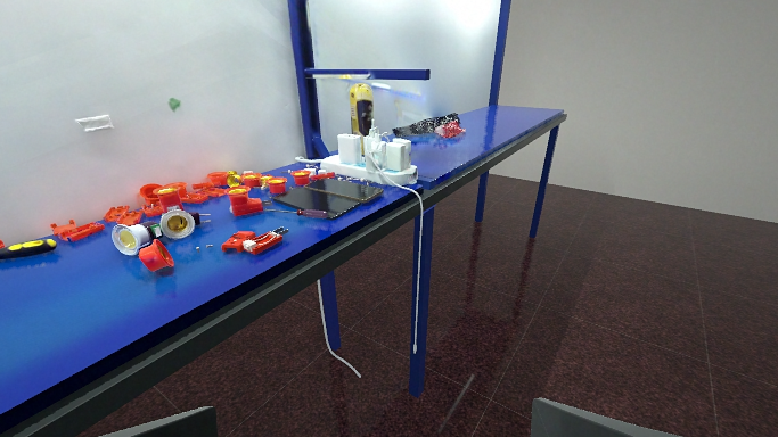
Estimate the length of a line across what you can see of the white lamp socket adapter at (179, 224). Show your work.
Real size ~ 6.3 cm
Opposite edges: (159, 224), (200, 224)
Apparent size = 200 - 159 = 41 px
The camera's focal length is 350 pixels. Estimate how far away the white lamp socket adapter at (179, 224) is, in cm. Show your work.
Distance from the camera = focal length * real size / apparent size = 350 * 6.3 / 41 = 53.8 cm
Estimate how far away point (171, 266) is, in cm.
47.3
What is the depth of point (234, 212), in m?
0.630
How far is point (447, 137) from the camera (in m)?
1.221
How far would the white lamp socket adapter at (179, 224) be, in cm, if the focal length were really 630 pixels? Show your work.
Distance from the camera = focal length * real size / apparent size = 630 * 6.3 / 41 = 96.8 cm
